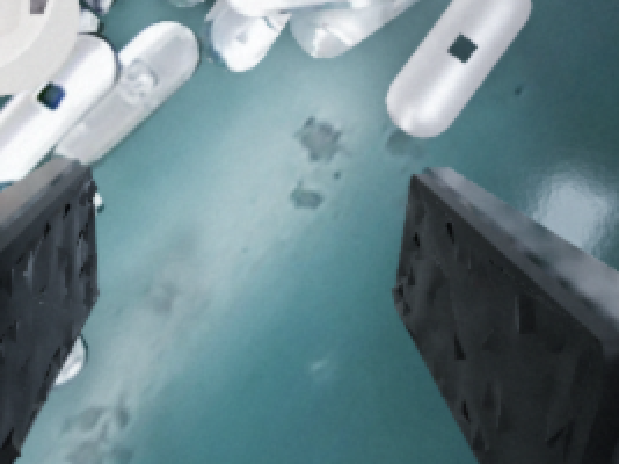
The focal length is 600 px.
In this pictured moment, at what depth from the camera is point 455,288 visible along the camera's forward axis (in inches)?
2.87

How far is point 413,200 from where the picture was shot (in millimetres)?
90

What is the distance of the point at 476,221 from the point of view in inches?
2.82

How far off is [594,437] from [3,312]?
0.164 ft

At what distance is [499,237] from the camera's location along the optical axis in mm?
67

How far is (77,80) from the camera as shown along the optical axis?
15.8cm

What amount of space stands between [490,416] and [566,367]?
16 mm

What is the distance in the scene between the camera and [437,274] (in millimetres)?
80

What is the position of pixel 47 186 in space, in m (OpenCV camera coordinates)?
(-0.034, -0.006, 0.072)

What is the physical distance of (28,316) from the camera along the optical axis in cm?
6.0

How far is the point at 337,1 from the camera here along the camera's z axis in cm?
16.7

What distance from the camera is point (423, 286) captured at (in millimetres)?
85

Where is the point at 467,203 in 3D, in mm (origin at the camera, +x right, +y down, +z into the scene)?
(18, -3, 77)

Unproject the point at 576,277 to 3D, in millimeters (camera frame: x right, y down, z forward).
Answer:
(22, 4, 56)
